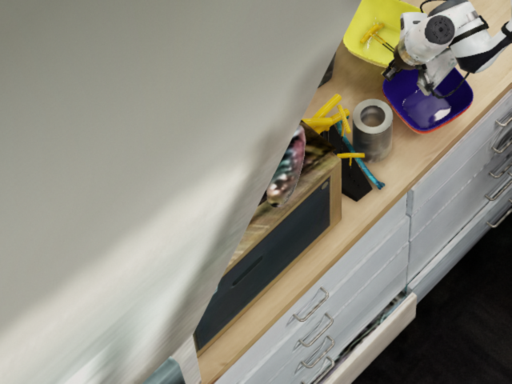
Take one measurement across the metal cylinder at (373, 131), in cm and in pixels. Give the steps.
Real span ≈ 9.7 cm
Edge pixels: (353, 131), (391, 131)
Apparent span = 391 - 353 = 38 px
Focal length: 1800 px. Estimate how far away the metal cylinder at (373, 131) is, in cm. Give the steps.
Distance from the camera = focal length * real span / apparent span = 1800 * 9.7 / 38 = 459.5 cm
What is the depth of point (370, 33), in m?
4.749
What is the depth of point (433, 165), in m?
4.623
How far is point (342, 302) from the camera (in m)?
4.745
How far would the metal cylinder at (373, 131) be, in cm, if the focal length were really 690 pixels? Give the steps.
Distance from the camera = focal length * real span / apparent span = 690 * 9.7 / 38 = 176.1 cm
